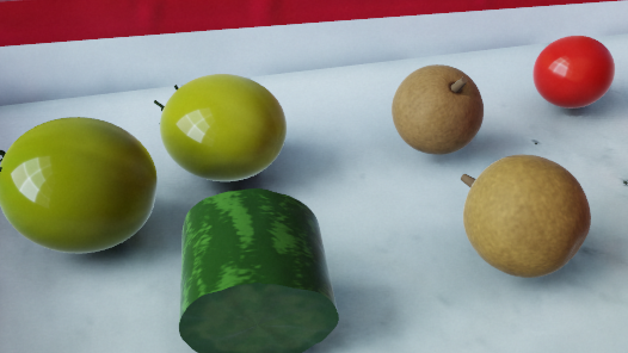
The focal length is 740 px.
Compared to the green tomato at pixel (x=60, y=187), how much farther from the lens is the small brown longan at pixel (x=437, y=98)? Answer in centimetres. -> 4.8cm
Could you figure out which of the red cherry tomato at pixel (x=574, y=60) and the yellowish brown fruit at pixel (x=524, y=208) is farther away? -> The red cherry tomato
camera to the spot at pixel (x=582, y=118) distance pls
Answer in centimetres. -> 25.5cm
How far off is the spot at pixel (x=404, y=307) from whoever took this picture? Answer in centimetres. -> 17.2cm
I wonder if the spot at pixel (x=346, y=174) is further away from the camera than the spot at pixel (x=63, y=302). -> Yes
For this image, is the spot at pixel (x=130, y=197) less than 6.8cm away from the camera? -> No
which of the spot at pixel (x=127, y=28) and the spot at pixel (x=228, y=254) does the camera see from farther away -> The spot at pixel (x=127, y=28)
